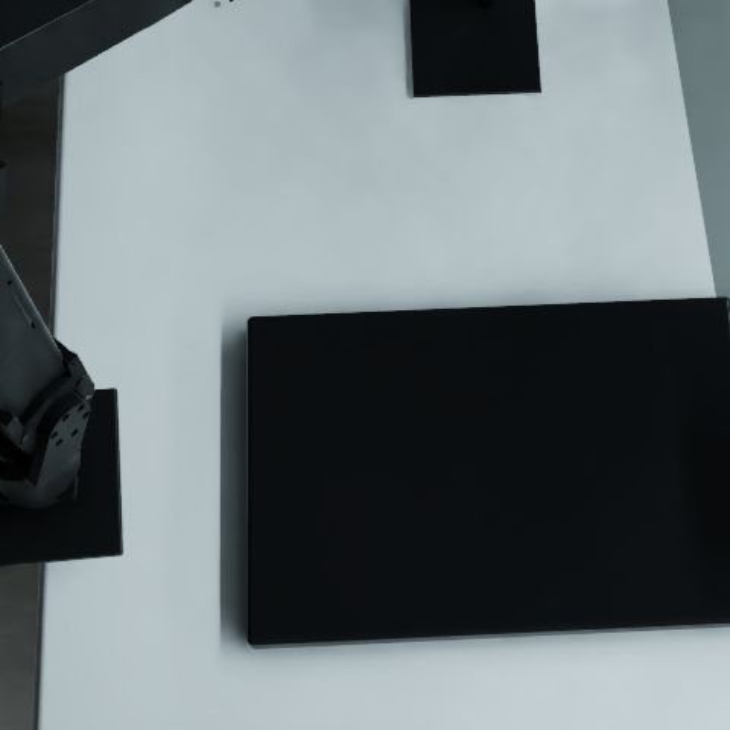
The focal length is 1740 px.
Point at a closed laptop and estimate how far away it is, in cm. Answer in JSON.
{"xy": [479, 422], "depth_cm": 132.8}
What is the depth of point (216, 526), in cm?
131.9
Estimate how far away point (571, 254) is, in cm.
140.4
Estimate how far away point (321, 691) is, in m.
1.274
